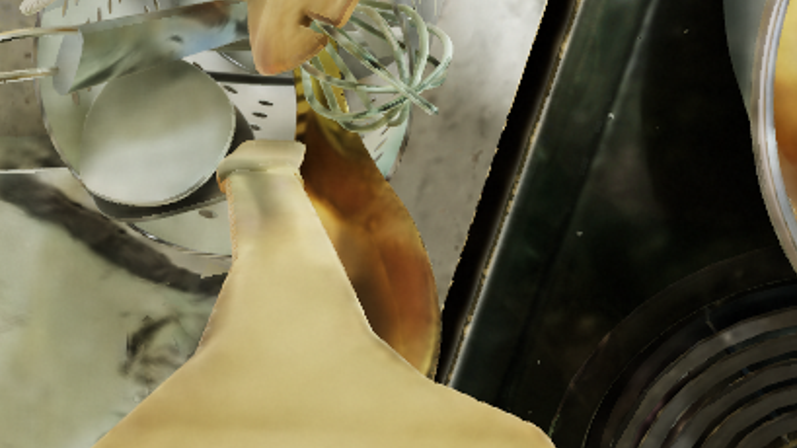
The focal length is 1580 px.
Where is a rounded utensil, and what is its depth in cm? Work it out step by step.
Pixel: (170, 106)
Endpoints: (80, 161), (233, 112)
Span in pixels = sqrt((233 - 80)^2 + (161 - 112)^2) = 161 px
Physical span ≈ 5.3 cm
Distance = focal length * physical span / span in pixels = 1580 * 5.3 / 161 = 52.0 cm
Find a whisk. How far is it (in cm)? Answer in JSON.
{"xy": [402, 102], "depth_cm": 44.8}
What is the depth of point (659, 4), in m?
0.60
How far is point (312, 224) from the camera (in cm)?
27.6
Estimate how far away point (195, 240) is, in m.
0.52
